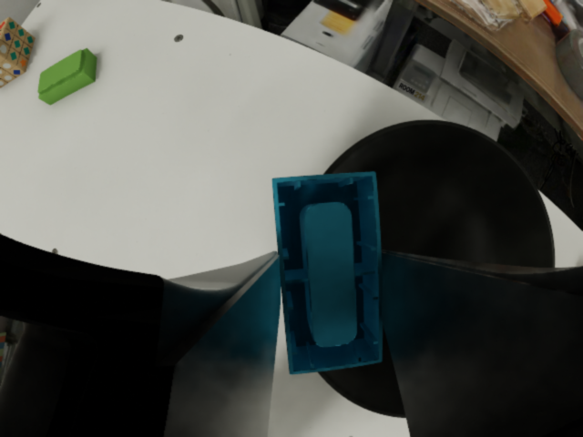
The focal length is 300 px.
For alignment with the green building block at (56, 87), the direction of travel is left.
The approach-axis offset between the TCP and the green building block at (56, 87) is 171 millimeters.
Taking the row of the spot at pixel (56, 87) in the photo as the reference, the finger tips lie below it.
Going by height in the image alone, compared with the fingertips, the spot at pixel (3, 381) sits lower.
